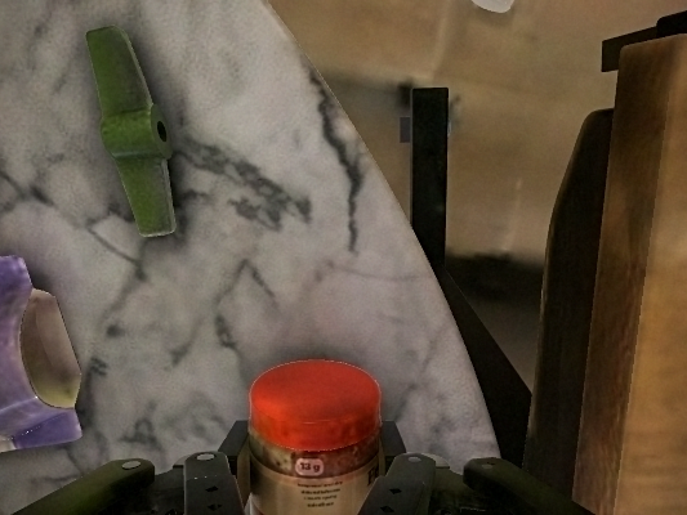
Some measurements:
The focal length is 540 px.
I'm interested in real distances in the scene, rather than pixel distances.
spatial distance the spot at pixel (218, 276) to the spot at pixel (379, 383): 75 mm
real distance the spot at pixel (536, 102) to the spot at pixel (190, 183): 842 mm
the spot at pixel (610, 393)-the spot at pixel (58, 359) closer to camera: The spot at pixel (610, 393)
viewer distance to the spot at pixel (190, 183): 191 mm
camera proximity the spot at pixel (379, 383) vs the spot at pixel (536, 102): The spot at pixel (379, 383)
estimated depth of the spot at pixel (218, 276): 200 mm
depth reading for the spot at pixel (68, 63): 179 mm
